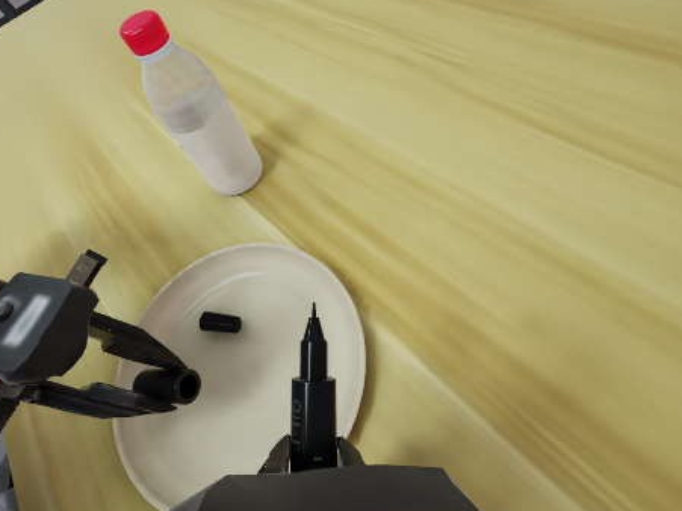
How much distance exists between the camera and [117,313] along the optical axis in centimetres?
32.7

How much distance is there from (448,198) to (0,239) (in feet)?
1.692

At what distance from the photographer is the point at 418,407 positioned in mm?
248

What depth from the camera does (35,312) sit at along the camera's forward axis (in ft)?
0.435

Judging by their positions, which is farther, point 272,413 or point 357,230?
point 357,230

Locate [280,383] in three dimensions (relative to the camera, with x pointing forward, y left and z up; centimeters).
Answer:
(26.7, 4.6, -9.3)

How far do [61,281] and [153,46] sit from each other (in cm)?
19.0

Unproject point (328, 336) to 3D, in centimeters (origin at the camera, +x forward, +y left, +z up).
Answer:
(27.7, 1.0, -6.0)

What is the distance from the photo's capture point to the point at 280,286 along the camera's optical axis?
30.4 cm

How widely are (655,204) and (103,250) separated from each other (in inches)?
19.50

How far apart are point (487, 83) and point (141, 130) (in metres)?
0.427

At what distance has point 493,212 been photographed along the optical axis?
30.4 cm

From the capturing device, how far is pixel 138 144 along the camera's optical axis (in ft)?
1.452

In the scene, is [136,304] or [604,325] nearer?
[604,325]

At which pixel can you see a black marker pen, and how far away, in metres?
[316, 428], 0.125 metres

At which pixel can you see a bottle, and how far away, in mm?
(179,99), 264 mm

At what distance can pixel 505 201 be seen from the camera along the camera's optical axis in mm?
306

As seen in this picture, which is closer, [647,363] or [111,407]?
[111,407]

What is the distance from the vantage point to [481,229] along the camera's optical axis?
299 mm
